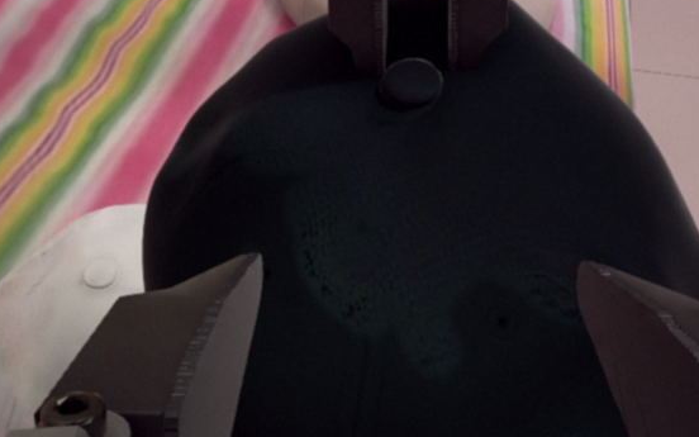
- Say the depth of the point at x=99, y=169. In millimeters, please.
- Approximately 572 mm.
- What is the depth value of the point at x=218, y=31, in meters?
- Approximately 0.689 m.
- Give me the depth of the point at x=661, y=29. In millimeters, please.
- Approximately 1550 mm.
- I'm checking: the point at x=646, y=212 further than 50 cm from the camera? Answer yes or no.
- No.
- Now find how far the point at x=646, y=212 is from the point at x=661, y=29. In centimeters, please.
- Approximately 151.5 cm.
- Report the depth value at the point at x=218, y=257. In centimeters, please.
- Approximately 18.8 cm.
